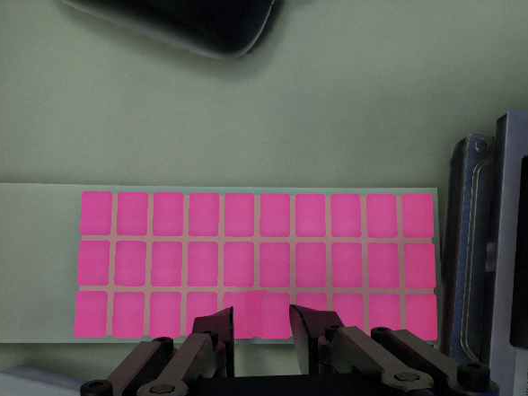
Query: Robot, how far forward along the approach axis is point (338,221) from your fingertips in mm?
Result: 14 millimeters.
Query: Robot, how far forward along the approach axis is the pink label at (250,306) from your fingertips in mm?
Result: 5 millimeters.
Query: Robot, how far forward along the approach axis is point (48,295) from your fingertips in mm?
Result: 7 millimeters.
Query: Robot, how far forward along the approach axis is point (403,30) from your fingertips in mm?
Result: 41 millimeters.
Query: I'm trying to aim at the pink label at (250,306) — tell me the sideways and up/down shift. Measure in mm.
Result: Left by 4 millimeters, then up by 1 millimeter.
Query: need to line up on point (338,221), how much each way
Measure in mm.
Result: Right by 33 millimeters, then up by 36 millimeters.
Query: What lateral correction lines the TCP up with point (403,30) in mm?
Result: Right by 67 millimeters.
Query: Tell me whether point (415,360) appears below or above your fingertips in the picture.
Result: In the picture, point (415,360) is below the fingertips.
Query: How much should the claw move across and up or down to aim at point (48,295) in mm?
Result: Left by 88 millimeters, then up by 6 millimeters.
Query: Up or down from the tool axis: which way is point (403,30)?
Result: Go up.
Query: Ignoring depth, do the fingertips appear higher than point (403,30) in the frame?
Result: No.
